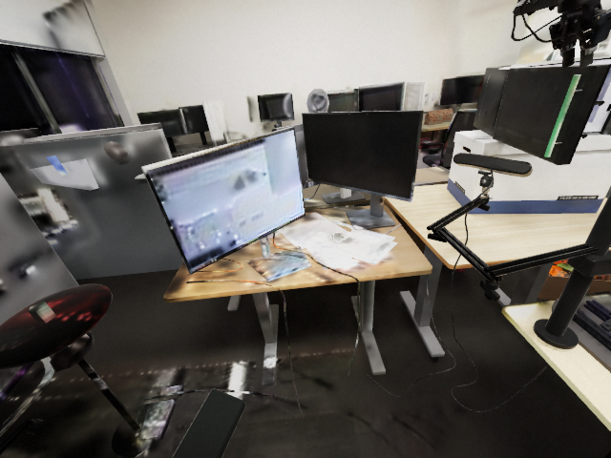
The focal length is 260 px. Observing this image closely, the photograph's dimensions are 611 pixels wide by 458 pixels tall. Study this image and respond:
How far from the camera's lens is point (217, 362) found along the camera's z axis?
151.2 cm

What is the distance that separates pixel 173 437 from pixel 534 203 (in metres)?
1.93

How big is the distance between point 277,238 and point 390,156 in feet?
2.04

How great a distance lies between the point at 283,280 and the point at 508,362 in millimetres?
1328

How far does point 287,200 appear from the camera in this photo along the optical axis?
3.384 feet

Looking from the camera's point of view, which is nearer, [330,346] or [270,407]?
[270,407]

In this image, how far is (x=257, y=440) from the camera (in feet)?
3.79

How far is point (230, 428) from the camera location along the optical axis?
48.1 cm

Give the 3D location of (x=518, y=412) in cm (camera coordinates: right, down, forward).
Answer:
(96.5, 83.1, 115.5)

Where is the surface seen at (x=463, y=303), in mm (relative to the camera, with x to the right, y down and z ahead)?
(1061, 503, 1717)

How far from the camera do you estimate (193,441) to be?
46.9 centimetres

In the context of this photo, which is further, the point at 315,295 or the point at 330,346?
the point at 315,295

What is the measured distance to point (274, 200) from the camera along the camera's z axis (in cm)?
98.4

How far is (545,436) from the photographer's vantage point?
1074mm

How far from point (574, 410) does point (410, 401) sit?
2.289 ft

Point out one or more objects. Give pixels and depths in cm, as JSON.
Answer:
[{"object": "monitor", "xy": [373, 152], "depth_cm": 108.9}]

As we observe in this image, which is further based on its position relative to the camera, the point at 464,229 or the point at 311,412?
the point at 311,412

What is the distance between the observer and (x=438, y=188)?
144.8 cm
